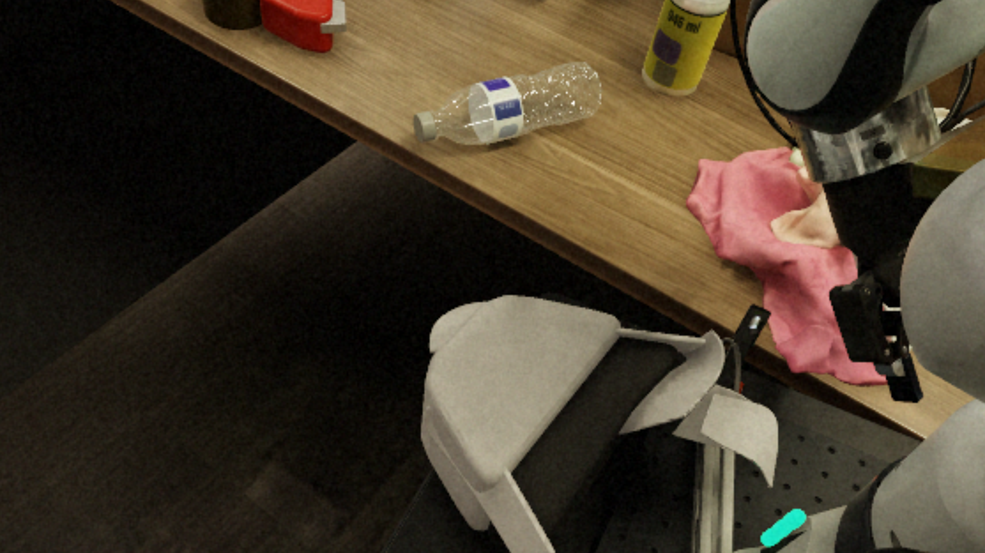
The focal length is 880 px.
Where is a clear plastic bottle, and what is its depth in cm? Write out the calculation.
Location: (572, 90)
Opposite edges: (435, 125), (600, 84)
Apparent size = sqrt((600 - 435)^2 + (125 - 84)^2) = 170 px
Physical size ≈ 19.0 cm
Depth = focal length * physical size / apparent size = 880 * 19.0 / 170 = 98.4 cm
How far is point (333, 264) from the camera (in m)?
1.74
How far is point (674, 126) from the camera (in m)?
1.01
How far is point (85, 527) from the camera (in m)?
1.39
